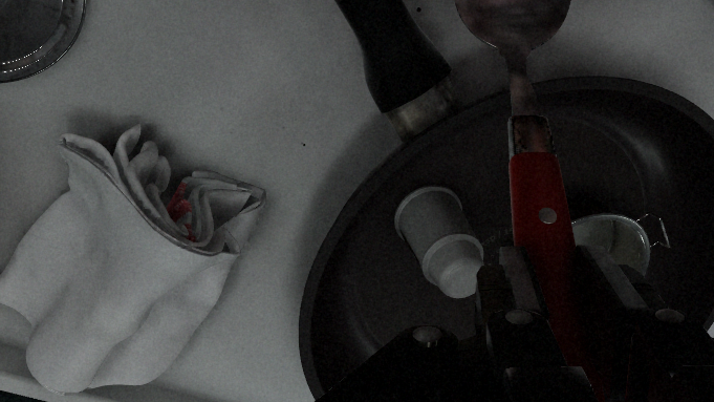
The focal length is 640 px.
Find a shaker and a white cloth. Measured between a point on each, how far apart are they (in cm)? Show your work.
Shaker: pixel (415, 216), depth ≈ 39.3 cm
White cloth: pixel (122, 322), depth ≈ 31.7 cm
Offset in the image plane ≈ 15.6 cm
Depth offset = 39.3 - 31.7 = 7.6 cm
Straight-line distance = √(offset in the image plane² + depth offset²) = √(15.6² + 7.6²) = 17.4 cm
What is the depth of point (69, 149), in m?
0.306
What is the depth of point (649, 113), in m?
0.407
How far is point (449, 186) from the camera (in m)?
0.414
